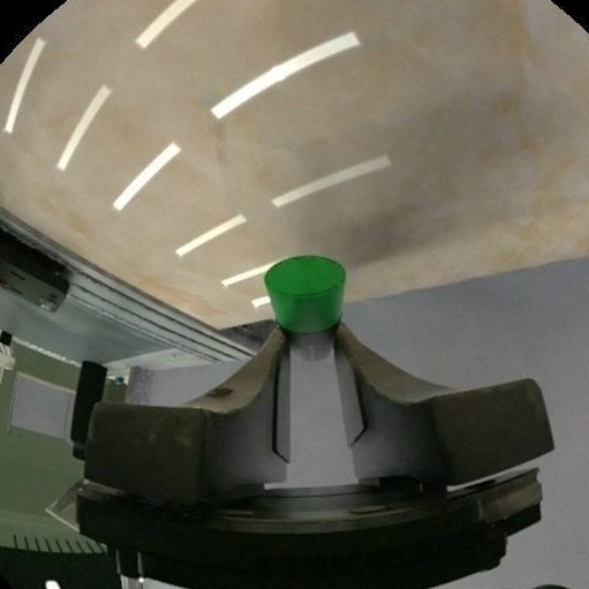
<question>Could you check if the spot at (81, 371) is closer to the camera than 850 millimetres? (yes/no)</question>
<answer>Yes</answer>
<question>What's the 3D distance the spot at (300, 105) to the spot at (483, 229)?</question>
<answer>About 106 millimetres</answer>
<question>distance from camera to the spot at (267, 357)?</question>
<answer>About 98 millimetres</answer>
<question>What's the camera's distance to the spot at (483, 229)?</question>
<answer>About 115 millimetres</answer>
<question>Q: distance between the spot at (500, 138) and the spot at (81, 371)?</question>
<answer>About 689 millimetres</answer>
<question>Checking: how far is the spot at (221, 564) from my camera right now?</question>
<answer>About 20 millimetres</answer>
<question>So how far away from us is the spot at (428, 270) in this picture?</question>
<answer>About 152 millimetres</answer>
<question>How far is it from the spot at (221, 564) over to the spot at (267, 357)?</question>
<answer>About 79 millimetres</answer>
